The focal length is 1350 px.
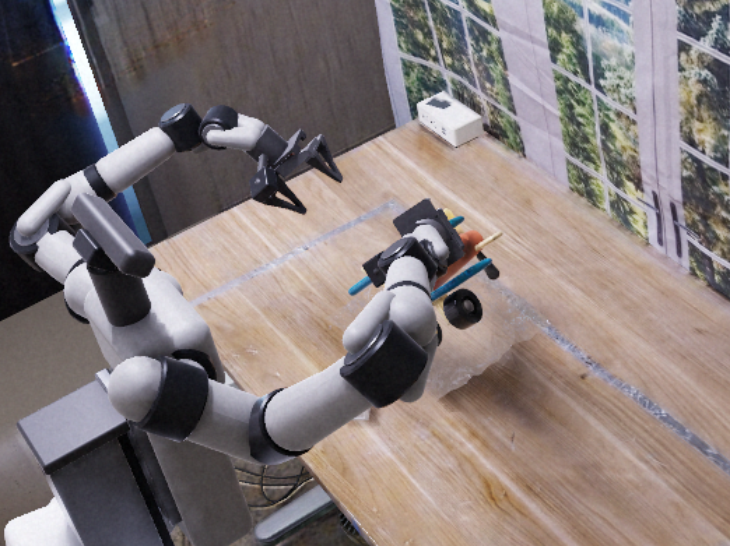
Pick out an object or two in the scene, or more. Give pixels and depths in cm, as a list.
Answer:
- white rectangular box [431,113]: 277.4 cm

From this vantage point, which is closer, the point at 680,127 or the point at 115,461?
the point at 115,461

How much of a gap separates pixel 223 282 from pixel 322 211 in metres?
0.26

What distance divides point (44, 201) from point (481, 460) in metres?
0.79

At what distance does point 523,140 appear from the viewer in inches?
104.69

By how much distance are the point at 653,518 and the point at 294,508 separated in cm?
139.4

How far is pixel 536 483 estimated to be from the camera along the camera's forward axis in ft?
6.68

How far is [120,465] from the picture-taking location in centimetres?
182.6

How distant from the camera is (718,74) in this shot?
198.5cm

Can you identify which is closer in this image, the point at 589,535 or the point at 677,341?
the point at 589,535

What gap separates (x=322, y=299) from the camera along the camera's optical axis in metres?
2.46

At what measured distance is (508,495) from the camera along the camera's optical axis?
2.03 metres

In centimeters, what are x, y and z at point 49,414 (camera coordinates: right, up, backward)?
(-42.3, -19.0, -182.8)

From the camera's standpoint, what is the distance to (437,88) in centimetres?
287.4

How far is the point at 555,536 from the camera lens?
195.5 cm

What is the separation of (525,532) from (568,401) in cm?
26.8

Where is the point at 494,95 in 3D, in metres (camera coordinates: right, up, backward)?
(0.256, 0.352, -2.667)

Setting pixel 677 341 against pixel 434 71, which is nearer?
pixel 677 341
